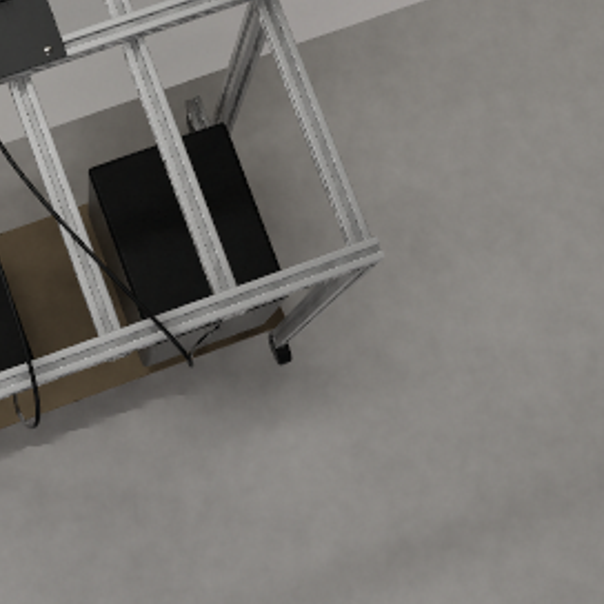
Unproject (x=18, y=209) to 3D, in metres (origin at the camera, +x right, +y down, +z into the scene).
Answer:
(-0.362, -0.117, 2.156)

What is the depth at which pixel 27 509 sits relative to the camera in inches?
83.08

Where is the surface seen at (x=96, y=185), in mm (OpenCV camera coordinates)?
(-222, -125, 1820)

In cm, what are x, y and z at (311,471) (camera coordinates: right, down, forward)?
(1.2, 21.3, 216.1)

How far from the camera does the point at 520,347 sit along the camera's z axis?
221.5 centimetres

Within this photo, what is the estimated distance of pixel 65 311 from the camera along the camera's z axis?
2.059 meters

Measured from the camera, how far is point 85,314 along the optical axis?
206.2cm

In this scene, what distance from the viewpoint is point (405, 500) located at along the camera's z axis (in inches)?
85.46

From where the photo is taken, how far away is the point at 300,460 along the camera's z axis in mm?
2161

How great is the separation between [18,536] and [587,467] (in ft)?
2.373

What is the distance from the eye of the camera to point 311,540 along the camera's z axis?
2150 millimetres

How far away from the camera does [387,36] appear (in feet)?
7.374

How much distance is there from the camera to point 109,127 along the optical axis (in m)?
2.185
